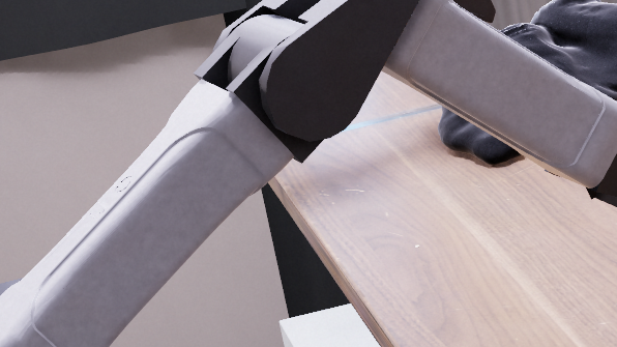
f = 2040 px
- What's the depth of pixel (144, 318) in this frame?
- 3.38 meters
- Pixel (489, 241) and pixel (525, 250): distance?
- 0.04 meters
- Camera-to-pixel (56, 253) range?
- 1.18 meters
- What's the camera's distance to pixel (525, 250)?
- 1.57 meters
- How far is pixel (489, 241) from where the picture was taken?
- 1.60 meters
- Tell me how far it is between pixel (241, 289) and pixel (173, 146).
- 2.23 meters
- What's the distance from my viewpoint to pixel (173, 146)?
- 1.18 meters
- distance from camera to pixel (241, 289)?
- 3.40 meters
